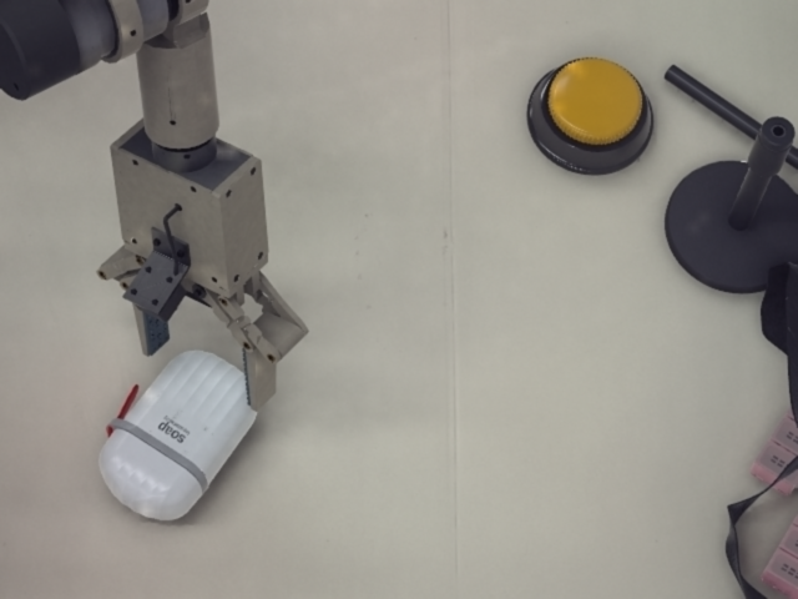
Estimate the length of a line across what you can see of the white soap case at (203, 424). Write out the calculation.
Real size ≈ 6.5 cm
Edges: (150, 387), (235, 446)
Apparent size = √((235 − 150)² + (446 − 387)²) = 103 px
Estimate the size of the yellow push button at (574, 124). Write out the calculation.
Real size ≈ 8.2 cm
Edges: (536, 144), (644, 90)
Apparent size = √((644 − 536)² + (144 − 90)²) = 121 px
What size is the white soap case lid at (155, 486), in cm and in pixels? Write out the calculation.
Real size ≈ 6.6 cm
Edges: (101, 451), (189, 509)
Apparent size = √((189 − 101)² + (509 − 451)²) = 105 px
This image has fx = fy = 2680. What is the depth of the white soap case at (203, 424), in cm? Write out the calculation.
Depth = focal length × real size / apparent size = 2680 × 6.5 / 103 = 169.1 cm
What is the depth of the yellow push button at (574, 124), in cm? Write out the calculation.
Depth = focal length × real size / apparent size = 2680 × 8.2 / 121 = 181.6 cm
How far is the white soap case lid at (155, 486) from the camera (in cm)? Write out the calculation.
Depth = focal length × real size / apparent size = 2680 × 6.6 / 105 = 168.5 cm
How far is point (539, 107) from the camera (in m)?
1.81
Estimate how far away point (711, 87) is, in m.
1.85
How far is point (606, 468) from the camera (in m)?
1.73
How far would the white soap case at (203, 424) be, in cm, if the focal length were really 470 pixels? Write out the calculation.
Depth = focal length × real size / apparent size = 470 × 6.5 / 103 = 29.7 cm
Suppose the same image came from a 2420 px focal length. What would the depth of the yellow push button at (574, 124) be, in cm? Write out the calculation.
Depth = focal length × real size / apparent size = 2420 × 8.2 / 121 = 164.0 cm
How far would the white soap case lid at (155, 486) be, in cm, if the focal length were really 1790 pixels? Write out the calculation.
Depth = focal length × real size / apparent size = 1790 × 6.6 / 105 = 112.5 cm
